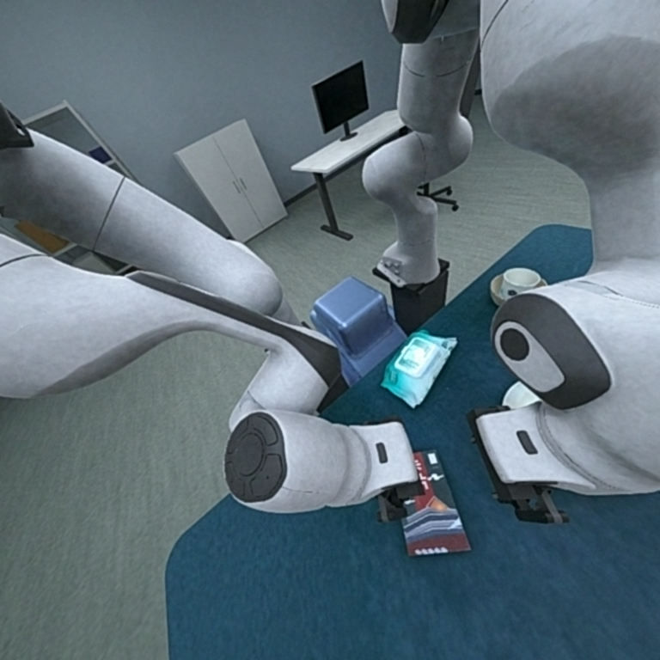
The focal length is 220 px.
Which is farther away in this picture, the surface at x=184, y=236 or the surface at x=588, y=245?
The surface at x=588, y=245.
depth of the surface at x=281, y=416
~204 mm.
Which object lies further away from the lens, the surface at x=565, y=158 or the surface at x=640, y=578?
The surface at x=640, y=578.
Estimate the distance from the camera to the surface at x=530, y=611.
~312 mm.
How far does the surface at x=405, y=296 lie from the point of view of this shot?
~812 mm.
Estimate the true distance between the surface at x=565, y=158 and the surface at x=530, y=611.
~568 mm.
